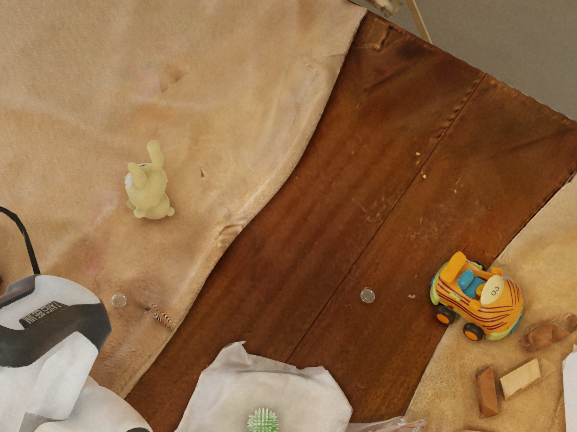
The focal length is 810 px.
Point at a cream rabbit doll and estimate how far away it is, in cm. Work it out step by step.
Position in the image: (141, 191)
Edges: (125, 186), (166, 177)
Size in pixels = sqrt((166 - 125)^2 + (186 - 177)^2) = 42 px
Actual size ≈ 5.6 cm
Distance from the camera = focal length * actual size / size in pixels = 810 * 5.6 / 42 = 108.0 cm
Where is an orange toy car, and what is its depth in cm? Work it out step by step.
Position in the image: (484, 293)
Edges: (436, 274), (517, 323)
Size in pixels = sqrt((517 - 436)^2 + (323 - 274)^2) = 95 px
Actual size ≈ 12.5 cm
Distance from the camera = focal length * actual size / size in pixels = 810 * 12.5 / 95 = 106.6 cm
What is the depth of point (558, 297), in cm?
112.2
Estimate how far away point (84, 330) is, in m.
0.700
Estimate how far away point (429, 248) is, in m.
1.152
